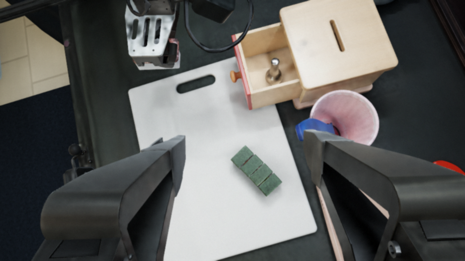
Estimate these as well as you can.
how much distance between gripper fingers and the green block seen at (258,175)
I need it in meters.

0.344 m.

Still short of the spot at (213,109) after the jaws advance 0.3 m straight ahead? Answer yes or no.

Yes.

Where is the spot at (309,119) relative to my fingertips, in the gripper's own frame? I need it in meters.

0.109 m to the right, 0.115 m down, 0.225 m forward.

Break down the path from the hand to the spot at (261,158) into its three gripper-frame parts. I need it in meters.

0.056 m to the right, 0.236 m down, 0.298 m forward.

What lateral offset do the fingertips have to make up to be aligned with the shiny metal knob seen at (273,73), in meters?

0.078 m to the right.

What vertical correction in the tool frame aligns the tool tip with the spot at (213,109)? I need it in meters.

0.172 m down.

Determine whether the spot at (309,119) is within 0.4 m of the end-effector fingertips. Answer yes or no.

Yes.

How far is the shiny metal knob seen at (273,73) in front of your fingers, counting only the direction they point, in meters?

0.365 m.

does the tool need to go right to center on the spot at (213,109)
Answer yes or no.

No.

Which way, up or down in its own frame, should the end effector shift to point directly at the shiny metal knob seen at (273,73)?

Down.

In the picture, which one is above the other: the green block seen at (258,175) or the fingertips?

The fingertips.

